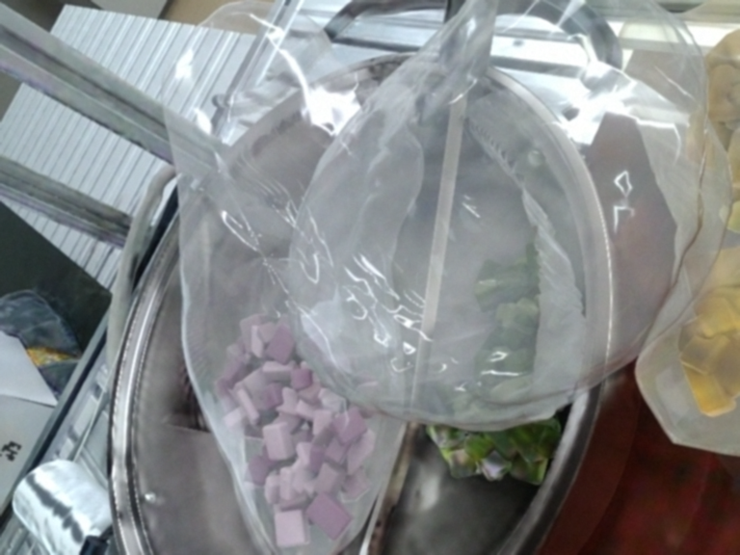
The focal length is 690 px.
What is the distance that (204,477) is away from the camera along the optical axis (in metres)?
0.385

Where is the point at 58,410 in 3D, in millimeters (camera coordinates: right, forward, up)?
(-257, 573, -110)

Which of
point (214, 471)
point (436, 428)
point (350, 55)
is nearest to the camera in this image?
point (436, 428)

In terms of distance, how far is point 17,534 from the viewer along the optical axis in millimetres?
546

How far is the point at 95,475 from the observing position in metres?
0.512

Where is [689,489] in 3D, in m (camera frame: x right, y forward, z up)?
(0.119, 0.258, -0.079)

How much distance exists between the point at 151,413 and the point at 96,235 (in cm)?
23.2

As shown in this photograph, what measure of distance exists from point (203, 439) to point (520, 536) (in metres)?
0.233

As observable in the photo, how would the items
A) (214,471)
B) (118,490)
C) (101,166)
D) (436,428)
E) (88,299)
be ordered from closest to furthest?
(436,428), (118,490), (214,471), (88,299), (101,166)

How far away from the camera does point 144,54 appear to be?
97.2 cm

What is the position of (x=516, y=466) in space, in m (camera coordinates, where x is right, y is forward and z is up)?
(0.058, 0.275, -0.075)

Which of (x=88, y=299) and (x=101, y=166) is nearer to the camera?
(x=88, y=299)

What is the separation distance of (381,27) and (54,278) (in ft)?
2.024

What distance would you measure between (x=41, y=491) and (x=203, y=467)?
10.7 cm

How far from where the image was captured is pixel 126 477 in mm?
354

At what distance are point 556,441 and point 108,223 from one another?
43.2 cm

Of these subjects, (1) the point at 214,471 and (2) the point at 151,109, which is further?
(2) the point at 151,109

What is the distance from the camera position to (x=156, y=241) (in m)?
0.566

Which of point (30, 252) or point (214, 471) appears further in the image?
point (30, 252)

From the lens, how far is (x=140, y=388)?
0.380 m

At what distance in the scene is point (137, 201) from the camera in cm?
83.1

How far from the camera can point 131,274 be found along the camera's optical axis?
54.9 cm

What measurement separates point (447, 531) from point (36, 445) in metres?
0.410
